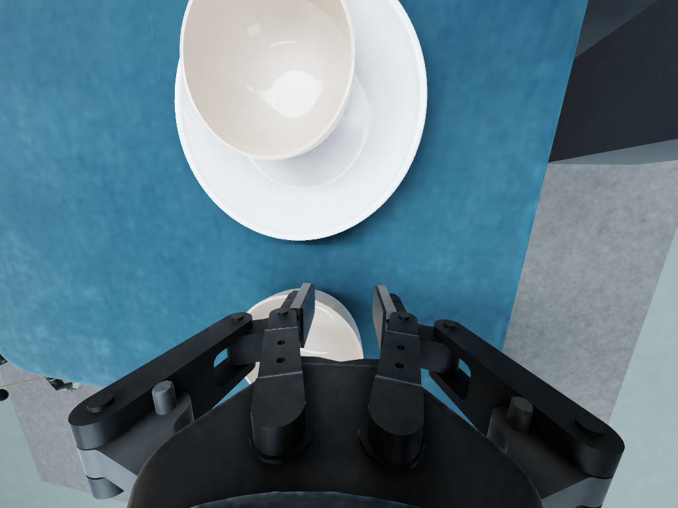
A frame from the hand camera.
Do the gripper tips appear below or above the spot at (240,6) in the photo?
below
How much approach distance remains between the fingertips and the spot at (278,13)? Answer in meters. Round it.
0.08
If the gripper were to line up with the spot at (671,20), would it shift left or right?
right
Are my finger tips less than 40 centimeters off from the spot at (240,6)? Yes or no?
yes
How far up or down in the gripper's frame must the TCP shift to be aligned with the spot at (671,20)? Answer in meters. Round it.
0.22 up
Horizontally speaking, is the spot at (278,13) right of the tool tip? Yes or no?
no
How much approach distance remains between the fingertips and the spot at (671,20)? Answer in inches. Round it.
6
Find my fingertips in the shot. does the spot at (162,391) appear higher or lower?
lower
